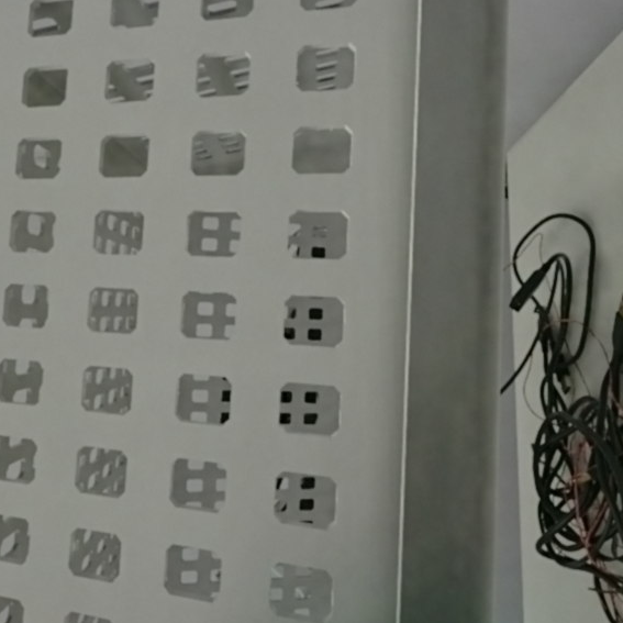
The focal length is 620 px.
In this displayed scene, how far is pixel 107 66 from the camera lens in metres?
0.08

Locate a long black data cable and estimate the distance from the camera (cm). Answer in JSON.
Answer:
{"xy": [562, 377], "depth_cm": 59.7}

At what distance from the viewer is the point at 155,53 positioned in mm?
82

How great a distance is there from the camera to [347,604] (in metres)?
0.07

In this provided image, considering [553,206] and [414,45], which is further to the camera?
[553,206]

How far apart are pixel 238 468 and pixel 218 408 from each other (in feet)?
0.77

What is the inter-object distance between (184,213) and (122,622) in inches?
2.07

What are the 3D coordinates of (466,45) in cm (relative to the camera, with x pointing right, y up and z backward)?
(1.6, 2.8, -6.2)

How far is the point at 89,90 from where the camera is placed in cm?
8.5

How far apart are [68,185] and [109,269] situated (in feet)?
0.05

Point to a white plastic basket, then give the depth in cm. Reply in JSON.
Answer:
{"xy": [414, 374], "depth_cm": 6.2}

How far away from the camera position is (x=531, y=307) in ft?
2.30

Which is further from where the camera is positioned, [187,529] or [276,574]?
[276,574]

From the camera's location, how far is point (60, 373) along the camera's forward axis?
8.6 cm

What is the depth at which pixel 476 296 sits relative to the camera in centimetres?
6.3

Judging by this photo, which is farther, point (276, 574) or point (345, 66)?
point (276, 574)

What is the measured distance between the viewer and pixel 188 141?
0.08 metres

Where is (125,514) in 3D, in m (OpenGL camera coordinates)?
(-0.024, -0.026, -0.082)

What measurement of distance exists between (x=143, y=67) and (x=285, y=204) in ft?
0.40
